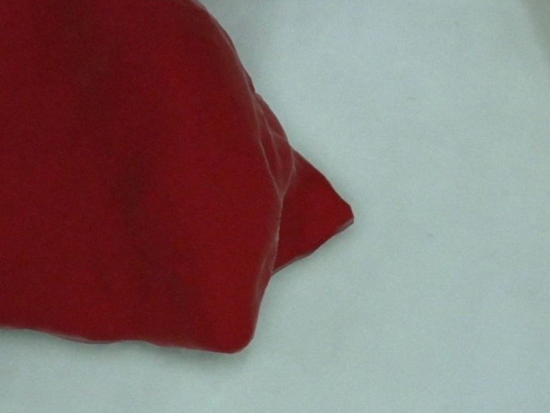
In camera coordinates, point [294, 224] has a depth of 191 millimeters.
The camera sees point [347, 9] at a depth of 269 millimeters.
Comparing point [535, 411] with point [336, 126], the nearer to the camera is point [535, 411].
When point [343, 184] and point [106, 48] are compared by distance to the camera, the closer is point [106, 48].
